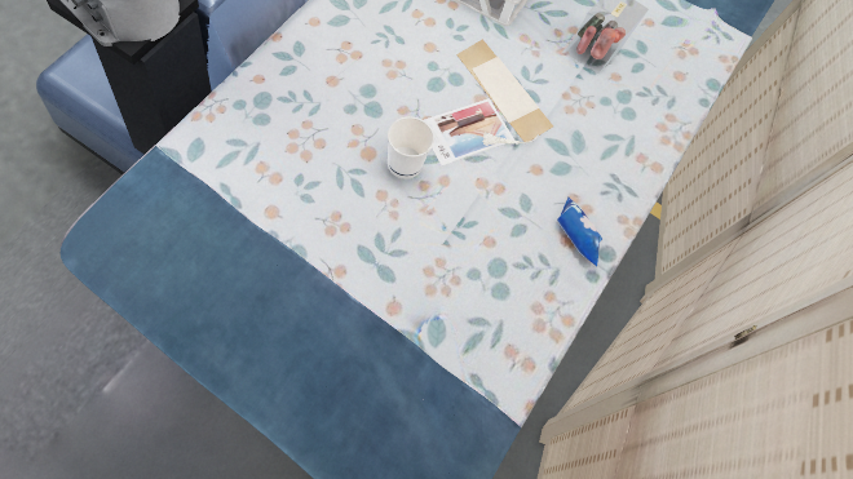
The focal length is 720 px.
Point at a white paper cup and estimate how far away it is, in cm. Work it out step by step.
Pixel: (415, 131)
Opposite edges: (410, 117), (410, 178)
Size in pixels = 178 − 117 = 61 px
True size ≈ 10.0 cm
Depth = focal length × true size ÷ size in pixels = 720 × 10.0 ÷ 61 = 118.0 cm
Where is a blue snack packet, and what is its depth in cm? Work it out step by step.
Pixel: (577, 222)
Opposite edges: (563, 206), (598, 255)
Size in pixels = √((598 − 563)² + (255 − 206)²) = 60 px
True size ≈ 9.9 cm
Depth = focal length × true size ÷ size in pixels = 720 × 9.9 ÷ 60 = 118.8 cm
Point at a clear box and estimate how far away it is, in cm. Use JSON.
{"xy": [613, 8], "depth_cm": 124.2}
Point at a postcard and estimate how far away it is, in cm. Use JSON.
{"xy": [459, 136], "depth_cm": 122.7}
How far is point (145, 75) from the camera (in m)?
1.301
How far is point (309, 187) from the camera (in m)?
1.162
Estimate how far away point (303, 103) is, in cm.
123.8
